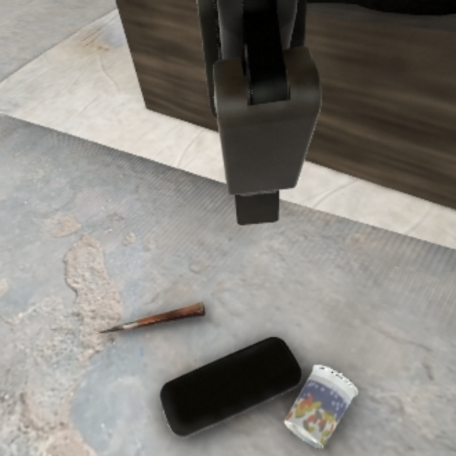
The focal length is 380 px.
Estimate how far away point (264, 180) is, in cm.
13.8
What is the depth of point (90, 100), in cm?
64.7
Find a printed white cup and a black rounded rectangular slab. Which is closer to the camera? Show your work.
Printed white cup: at (326, 408), depth ≈ 26.5 cm
Black rounded rectangular slab: at (196, 412), depth ≈ 29.5 cm
Comparison: 26.5 < 29.5
Closer to the camera: printed white cup
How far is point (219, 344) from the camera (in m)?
0.342
